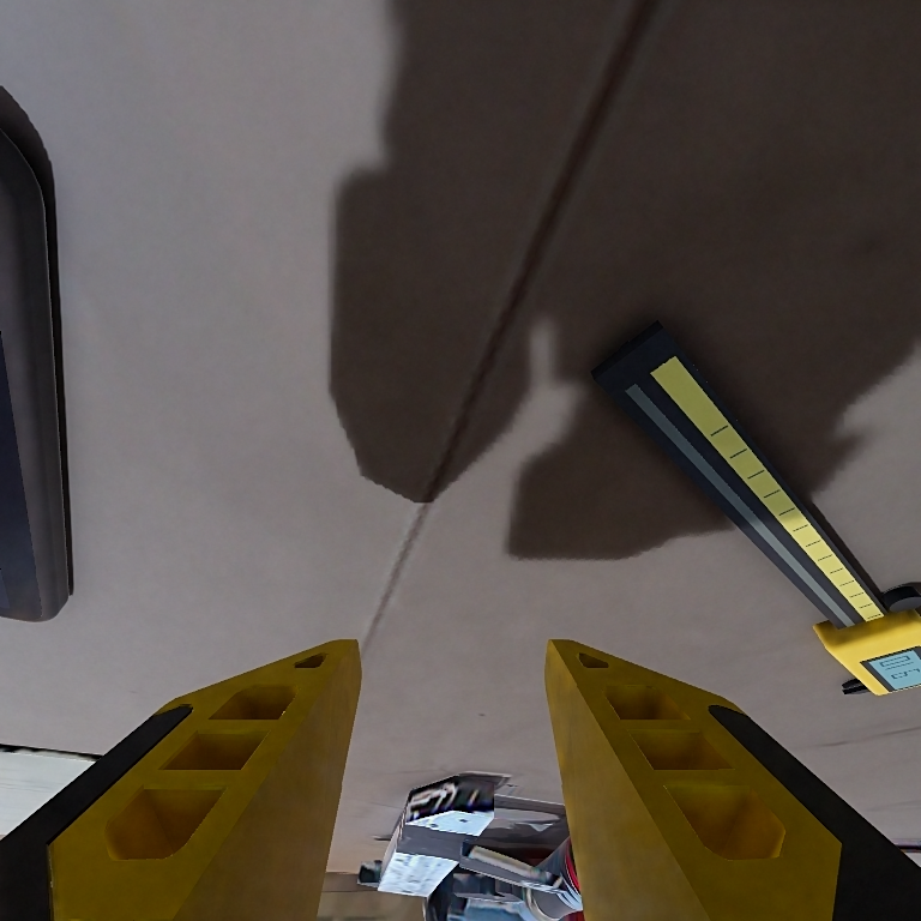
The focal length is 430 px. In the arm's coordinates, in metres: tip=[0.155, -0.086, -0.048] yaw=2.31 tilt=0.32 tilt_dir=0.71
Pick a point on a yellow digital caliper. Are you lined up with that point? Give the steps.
Yellow digital caliper: at (860, 632)
Spot straight below the gripper: (456, 532)
Error right in the image ≈ 0.146 m
Error up in the image ≈ -0.046 m
Image right, in the arm's axes = (cos(yaw), sin(yaw)) = (cos(2.31), sin(2.31)) = (-0.674, 0.739)
Image up, in the arm's axes = (-sin(yaw), cos(yaw)) = (-0.739, -0.674)
Move = error right × image right + error up × image up = 0.146 × (-0.674, 0.739) + (-0.046) × (-0.739, -0.674) = (-0.064, 0.139) m
Goal = tip + move = (0.155, -0.086) + (-0.064, 0.139) = (0.091, 0.053) m
Length of the move = √((-0.064)² + 0.139²) = 0.153 m
Lined up (within 0.02 m)? 0.153 ≥ 0.02, so no
